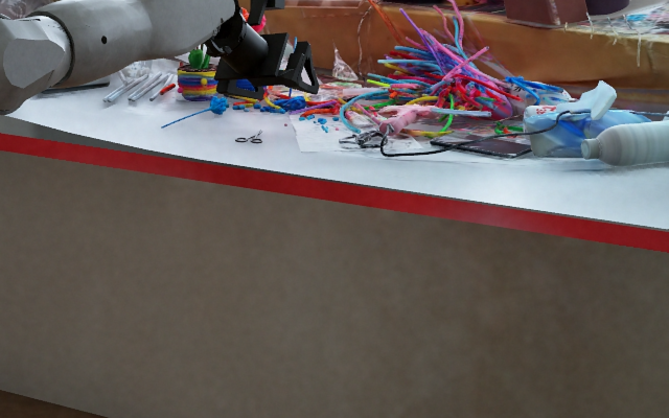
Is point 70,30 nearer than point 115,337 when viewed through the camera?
Yes

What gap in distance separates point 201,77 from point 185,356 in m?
0.82

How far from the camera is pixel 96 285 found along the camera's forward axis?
4.92 m

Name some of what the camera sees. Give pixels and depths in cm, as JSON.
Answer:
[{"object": "pink hot glue gun", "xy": [395, 116], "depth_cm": 392.1}, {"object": "water bottle", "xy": [617, 143], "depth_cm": 372.1}]

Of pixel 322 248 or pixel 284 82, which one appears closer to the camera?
pixel 284 82

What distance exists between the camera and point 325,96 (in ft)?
13.71

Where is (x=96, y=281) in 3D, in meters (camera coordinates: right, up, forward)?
(-0.454, -0.139, 4.919)

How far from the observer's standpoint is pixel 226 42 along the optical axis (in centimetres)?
339.5

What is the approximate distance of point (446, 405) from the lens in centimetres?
445.2

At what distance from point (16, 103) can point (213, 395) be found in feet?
6.05

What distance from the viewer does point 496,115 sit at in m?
4.03

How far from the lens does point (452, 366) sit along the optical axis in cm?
442.8

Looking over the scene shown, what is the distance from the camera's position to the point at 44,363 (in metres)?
5.05

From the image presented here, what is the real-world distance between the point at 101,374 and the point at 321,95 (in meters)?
1.02

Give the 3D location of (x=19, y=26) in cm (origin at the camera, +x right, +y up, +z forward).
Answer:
(-36.9, 21.4, 301.4)

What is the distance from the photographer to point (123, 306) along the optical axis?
4887 mm

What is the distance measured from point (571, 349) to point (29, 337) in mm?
1272

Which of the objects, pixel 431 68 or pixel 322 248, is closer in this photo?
pixel 431 68
